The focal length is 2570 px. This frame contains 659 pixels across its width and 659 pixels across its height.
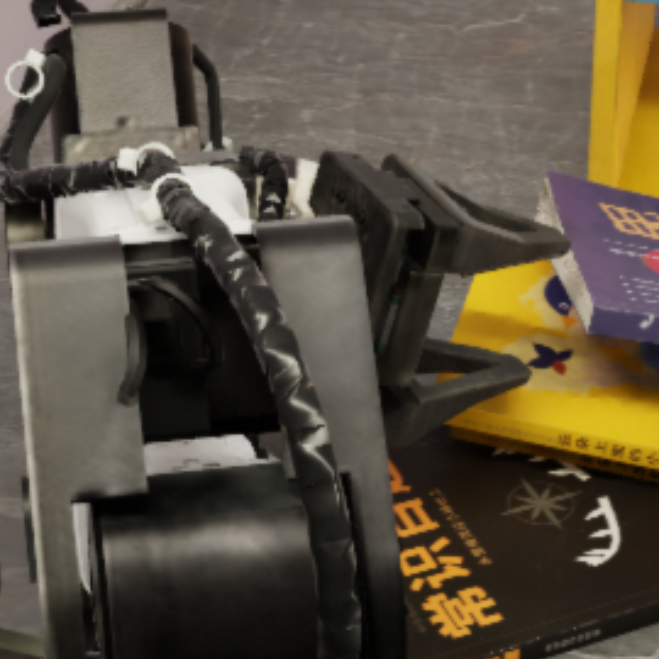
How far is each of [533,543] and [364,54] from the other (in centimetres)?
45.7

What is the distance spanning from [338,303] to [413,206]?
1.086 feet

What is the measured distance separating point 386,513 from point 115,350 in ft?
0.26

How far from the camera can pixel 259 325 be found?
2.039 ft

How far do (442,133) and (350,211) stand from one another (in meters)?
0.39

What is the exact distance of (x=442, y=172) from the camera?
4.411 feet

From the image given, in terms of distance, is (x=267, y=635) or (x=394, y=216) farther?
(x=394, y=216)

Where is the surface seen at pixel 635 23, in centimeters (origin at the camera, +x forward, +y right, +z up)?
(131.2, 15.7, 15.7)

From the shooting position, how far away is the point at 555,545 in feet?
3.51

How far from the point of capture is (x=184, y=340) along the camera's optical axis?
681 mm

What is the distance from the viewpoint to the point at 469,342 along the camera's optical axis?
112.7 centimetres

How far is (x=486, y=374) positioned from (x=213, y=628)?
0.42 m

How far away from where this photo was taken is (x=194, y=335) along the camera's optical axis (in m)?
0.68

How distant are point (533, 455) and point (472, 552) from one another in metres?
0.07

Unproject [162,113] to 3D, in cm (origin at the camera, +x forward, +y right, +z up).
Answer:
(94.4, -6.1, 7.9)

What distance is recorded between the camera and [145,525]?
2.117 feet

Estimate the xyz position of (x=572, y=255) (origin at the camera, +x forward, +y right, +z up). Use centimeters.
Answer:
(108.8, 10.3, 3.2)

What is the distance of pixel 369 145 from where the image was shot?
1368 millimetres

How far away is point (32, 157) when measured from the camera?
1.36 meters
